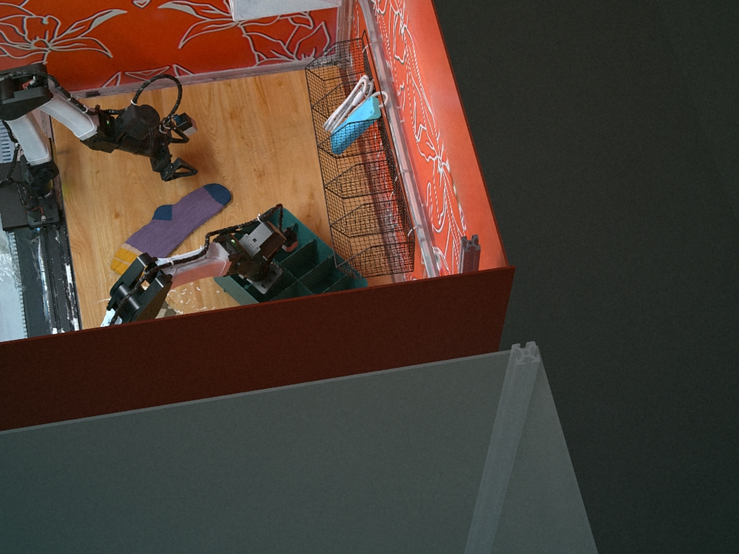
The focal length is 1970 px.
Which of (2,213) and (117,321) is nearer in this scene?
(117,321)

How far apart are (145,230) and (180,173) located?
0.503 ft

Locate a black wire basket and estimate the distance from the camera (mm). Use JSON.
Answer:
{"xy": [365, 60], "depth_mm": 4389}

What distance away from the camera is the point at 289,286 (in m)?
4.375

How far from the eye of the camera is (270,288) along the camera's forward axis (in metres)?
4.321

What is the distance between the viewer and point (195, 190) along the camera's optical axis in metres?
4.599

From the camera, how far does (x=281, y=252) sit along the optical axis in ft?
14.840

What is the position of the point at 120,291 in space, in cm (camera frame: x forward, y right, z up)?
(403.8, -51.0, -3.0)

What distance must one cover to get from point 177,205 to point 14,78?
535 millimetres

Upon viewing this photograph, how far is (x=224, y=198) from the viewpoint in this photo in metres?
4.590

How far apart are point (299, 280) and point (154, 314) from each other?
45.0 centimetres

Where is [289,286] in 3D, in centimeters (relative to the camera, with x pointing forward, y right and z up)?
(437.6, -17.7, -2.0)

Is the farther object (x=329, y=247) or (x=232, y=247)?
(x=329, y=247)

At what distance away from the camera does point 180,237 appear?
453.1cm

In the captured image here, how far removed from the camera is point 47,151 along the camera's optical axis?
441.1cm

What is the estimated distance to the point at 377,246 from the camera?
4.080 meters

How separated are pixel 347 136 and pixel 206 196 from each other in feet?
1.499
